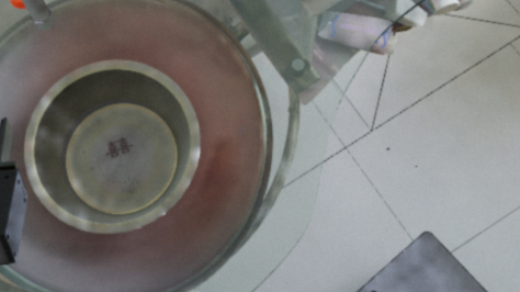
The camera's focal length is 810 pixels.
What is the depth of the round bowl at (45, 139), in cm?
102.2
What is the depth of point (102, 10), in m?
1.089
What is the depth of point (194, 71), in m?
1.089
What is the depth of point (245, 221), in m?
0.943
